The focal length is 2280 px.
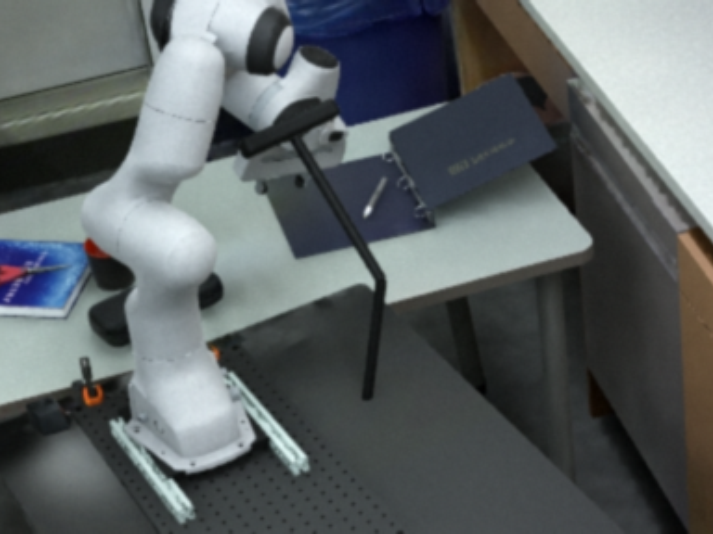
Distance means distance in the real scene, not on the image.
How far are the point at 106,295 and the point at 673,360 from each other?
1009mm

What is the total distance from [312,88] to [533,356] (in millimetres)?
1402

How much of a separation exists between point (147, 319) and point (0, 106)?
249.0 cm

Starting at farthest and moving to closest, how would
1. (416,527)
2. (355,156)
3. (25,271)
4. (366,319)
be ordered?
(355,156) > (25,271) > (366,319) > (416,527)

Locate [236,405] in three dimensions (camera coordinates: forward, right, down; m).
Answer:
(3.533, -0.186, 0.215)

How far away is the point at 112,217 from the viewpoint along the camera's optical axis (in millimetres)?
3339

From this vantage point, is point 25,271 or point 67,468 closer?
point 67,468

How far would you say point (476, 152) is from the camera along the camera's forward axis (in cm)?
412.2

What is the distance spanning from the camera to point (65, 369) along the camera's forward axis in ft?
12.573

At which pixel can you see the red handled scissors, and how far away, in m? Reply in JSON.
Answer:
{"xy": [12, 271], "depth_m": 4.048}

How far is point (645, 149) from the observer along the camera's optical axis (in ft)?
12.962

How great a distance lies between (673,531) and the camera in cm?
443.2

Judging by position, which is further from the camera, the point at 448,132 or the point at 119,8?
the point at 119,8

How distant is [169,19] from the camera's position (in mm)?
3326

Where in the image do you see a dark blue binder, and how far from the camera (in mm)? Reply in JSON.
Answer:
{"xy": [431, 160], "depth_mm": 4156}

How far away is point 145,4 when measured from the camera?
5591mm

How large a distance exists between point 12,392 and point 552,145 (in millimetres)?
1049

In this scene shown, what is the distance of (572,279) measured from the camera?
5.190 meters

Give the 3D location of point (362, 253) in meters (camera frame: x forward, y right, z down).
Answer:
(3.494, 0.010, -0.021)
